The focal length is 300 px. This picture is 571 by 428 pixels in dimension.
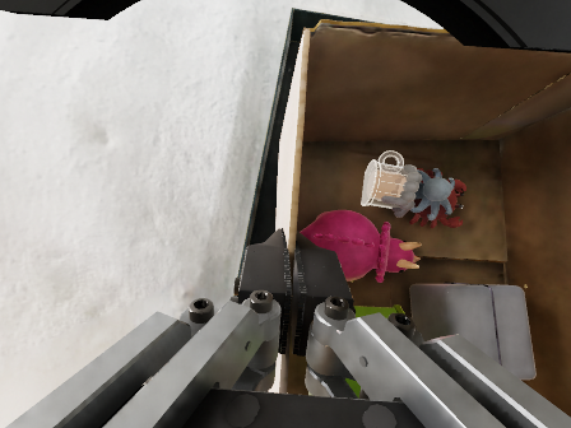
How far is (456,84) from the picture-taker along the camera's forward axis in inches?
5.83

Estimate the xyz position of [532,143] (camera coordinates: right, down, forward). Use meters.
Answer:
(0.139, -0.039, 0.186)

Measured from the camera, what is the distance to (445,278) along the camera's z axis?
0.19 metres

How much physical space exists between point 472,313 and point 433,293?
1.8cm

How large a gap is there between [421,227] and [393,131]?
6.1 cm

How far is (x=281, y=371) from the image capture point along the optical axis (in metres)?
0.09

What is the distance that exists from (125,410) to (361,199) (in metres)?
0.17

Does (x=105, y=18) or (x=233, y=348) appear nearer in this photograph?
(x=105, y=18)

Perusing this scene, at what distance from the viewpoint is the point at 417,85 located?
14.9cm

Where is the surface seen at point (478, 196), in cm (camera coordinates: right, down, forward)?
(11.8, -0.9, 19.8)

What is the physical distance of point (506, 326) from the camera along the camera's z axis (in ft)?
0.47

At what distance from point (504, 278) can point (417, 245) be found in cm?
7.9

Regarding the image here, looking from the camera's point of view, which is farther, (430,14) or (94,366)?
(94,366)

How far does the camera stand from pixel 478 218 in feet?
0.64

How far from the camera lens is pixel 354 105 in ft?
0.54

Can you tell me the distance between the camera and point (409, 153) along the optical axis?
20.4 centimetres

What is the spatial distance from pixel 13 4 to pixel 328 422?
52mm

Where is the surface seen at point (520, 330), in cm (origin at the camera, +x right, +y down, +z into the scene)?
(10.6, 5.5, 14.4)

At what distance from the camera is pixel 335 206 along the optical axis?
18.9cm
